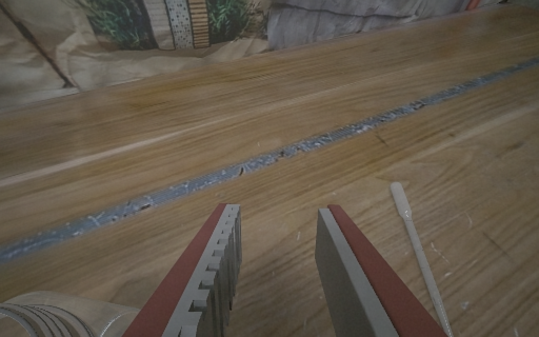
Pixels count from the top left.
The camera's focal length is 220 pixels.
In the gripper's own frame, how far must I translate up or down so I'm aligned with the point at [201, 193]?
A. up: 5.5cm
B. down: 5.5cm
B. down: 5.5cm
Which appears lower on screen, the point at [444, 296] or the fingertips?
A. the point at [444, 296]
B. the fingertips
A. the point at [444, 296]
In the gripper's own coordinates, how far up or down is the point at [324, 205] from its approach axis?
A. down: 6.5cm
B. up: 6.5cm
A. down: 6.5cm
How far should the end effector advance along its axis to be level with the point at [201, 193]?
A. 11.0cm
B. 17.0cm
B. 17.0cm
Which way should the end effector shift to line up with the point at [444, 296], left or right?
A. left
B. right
B. right
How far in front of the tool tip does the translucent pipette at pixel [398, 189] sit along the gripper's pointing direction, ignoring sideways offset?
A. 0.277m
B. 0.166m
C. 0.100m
B. 0.166m
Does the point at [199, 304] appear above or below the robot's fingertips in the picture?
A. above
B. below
B. below
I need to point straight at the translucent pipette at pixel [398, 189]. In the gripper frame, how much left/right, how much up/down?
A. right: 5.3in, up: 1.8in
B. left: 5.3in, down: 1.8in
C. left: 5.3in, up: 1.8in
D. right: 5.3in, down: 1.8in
D. right: 5.3in, down: 1.8in
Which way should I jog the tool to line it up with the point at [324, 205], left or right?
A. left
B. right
B. right
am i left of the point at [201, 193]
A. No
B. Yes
A. No
